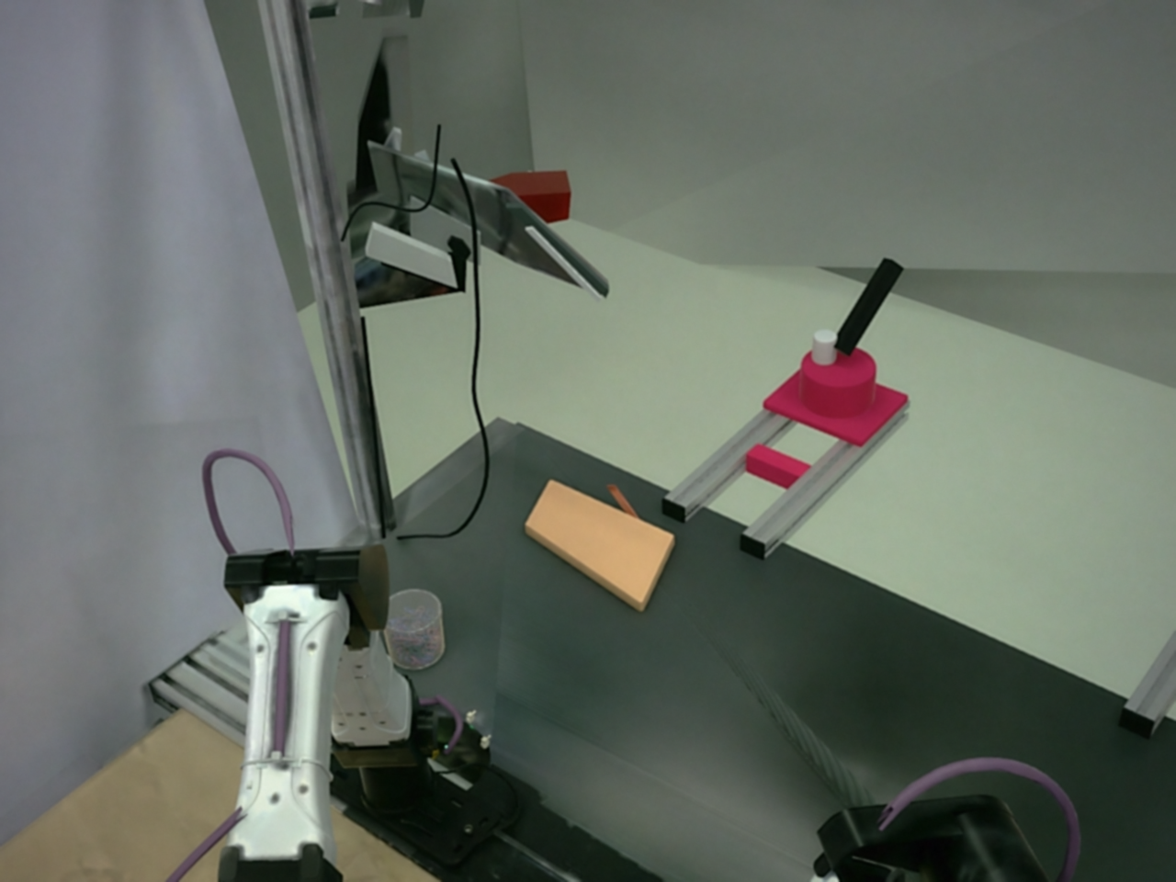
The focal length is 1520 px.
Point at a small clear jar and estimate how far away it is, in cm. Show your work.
Location: (418, 650)
Edge pixels: (389, 652), (443, 641)
Span in the image = sqrt((443 - 389)^2 + (652 - 641)^2) = 55 px
Physical span: about 5.5 cm
Depth = focal length * physical span / span in the image = 1520 * 5.5 / 55 = 152.0 cm
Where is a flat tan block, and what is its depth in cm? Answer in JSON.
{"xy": [571, 523], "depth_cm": 166.8}
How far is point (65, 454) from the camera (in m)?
1.345
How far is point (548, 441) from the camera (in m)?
1.809
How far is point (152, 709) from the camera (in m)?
1.558
